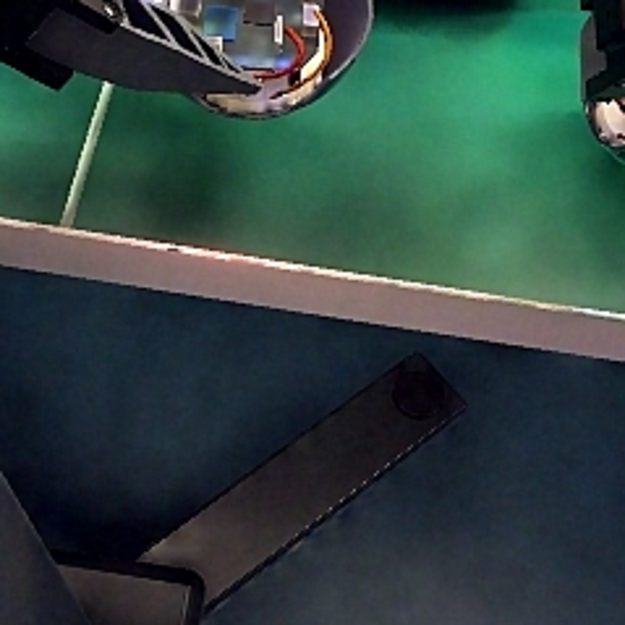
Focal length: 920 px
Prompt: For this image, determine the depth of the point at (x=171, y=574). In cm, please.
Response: 89.8

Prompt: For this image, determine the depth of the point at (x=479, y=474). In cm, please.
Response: 115.5

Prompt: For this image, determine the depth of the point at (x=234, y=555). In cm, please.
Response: 93.5

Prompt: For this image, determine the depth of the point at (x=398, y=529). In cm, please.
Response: 111.1

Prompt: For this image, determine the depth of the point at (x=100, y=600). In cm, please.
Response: 87.7

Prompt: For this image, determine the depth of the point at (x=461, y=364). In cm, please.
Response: 122.3

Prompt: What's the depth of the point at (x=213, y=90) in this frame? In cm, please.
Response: 28.7

